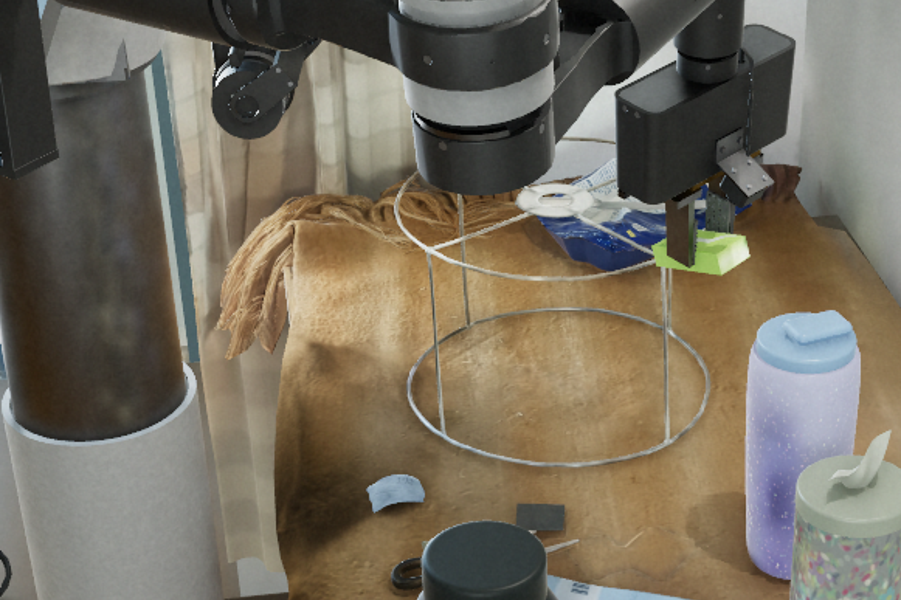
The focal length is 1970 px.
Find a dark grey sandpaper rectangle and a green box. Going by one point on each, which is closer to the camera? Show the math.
Dark grey sandpaper rectangle: pixel (535, 521), depth: about 182.6 cm
Green box: pixel (726, 253), depth: about 142.9 cm
Depths: 142.9 < 182.6
Answer: green box
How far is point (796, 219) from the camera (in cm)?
234.5
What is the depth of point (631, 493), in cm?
186.8
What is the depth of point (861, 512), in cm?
155.7
